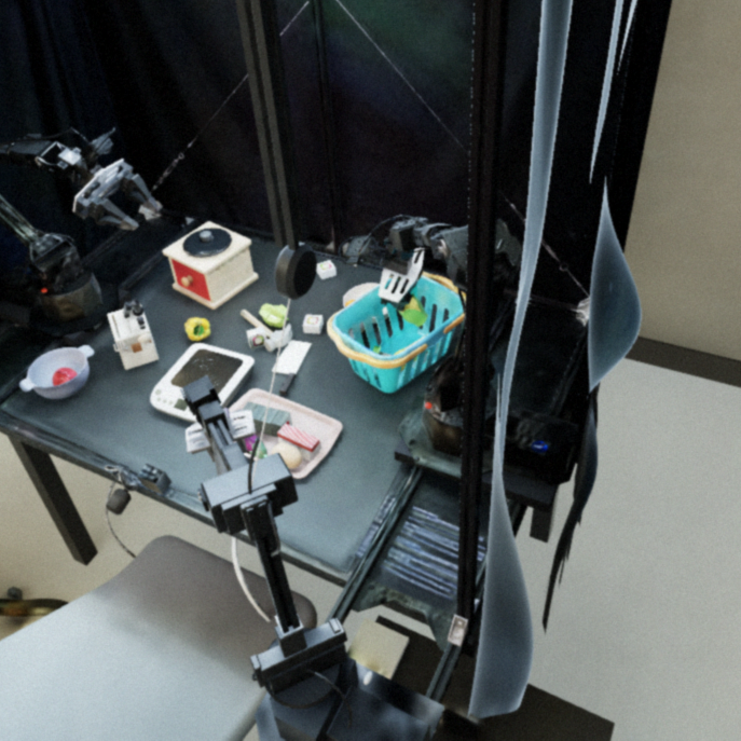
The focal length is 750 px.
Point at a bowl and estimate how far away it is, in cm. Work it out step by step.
Location: (59, 356)
Edges: (27, 377), (89, 370)
Size in pixels = sqrt((89 - 27)^2 + (377 - 370)^2) = 62 px
True size ≈ 12.6 cm
Depth = focal length * true size / size in pixels = 750 * 12.6 / 62 = 152.4 cm
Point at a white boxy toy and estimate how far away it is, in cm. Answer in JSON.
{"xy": [139, 350], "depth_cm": 160.2}
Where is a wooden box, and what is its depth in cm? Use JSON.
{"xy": [211, 279], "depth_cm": 169.1}
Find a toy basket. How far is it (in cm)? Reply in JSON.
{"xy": [347, 316], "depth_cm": 148.1}
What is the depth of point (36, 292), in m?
1.73
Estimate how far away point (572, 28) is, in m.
1.26
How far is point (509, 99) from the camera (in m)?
1.39
